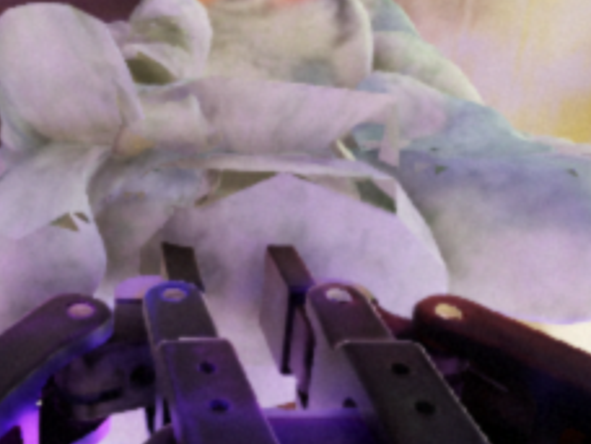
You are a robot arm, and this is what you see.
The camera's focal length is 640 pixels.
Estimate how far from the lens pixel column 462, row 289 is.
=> The depth is 202 mm.
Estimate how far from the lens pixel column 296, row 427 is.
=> The depth is 98 mm.
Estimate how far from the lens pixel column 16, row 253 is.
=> The depth is 124 mm.
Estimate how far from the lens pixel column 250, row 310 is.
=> The depth is 163 mm.
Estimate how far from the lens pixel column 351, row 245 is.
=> The depth is 165 mm.
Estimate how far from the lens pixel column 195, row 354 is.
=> The depth is 99 mm.
